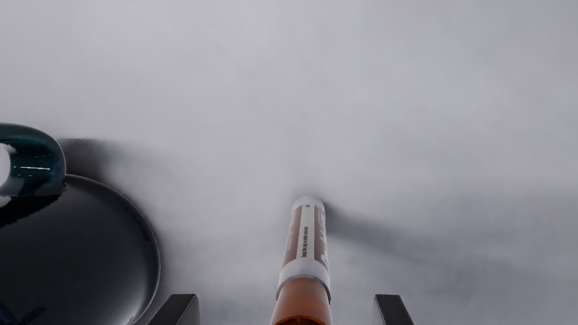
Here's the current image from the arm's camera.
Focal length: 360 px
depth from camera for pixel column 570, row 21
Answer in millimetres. 176
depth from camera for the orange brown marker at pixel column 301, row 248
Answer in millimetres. 128
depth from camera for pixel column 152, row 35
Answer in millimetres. 193
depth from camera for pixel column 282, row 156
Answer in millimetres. 198
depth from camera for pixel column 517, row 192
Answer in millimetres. 192
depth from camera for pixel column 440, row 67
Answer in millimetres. 184
